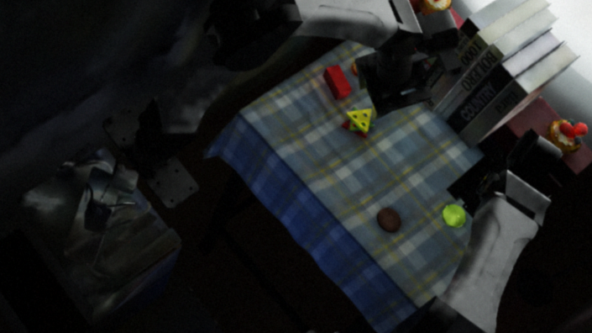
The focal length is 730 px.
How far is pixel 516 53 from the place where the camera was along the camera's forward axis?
1.308 metres

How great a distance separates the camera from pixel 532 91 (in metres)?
1.275

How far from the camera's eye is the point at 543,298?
225.8cm

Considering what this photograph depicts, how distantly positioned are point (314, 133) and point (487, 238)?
1.849ft

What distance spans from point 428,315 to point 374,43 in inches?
16.99

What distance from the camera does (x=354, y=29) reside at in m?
1.020

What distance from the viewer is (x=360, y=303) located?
142.4cm

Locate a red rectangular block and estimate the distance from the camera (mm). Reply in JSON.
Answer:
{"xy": [332, 81], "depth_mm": 1413}

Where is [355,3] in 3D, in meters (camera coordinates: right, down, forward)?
(0.082, -0.224, 1.007)

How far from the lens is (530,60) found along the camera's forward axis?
131.2 cm

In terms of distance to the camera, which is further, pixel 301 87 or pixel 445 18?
pixel 301 87

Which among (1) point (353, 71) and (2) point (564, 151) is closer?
(2) point (564, 151)

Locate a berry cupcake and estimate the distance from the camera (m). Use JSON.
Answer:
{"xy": [562, 136], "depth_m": 1.339}

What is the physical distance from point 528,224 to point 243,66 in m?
0.415

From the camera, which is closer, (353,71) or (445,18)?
(445,18)

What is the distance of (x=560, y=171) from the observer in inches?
41.58

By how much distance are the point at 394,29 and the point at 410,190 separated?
426 mm

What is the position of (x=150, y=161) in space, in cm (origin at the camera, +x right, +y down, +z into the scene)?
(-23.7, -0.9, 118.7)

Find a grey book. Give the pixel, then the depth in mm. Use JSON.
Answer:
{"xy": [543, 76], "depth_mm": 1300}

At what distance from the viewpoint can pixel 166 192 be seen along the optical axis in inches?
48.99
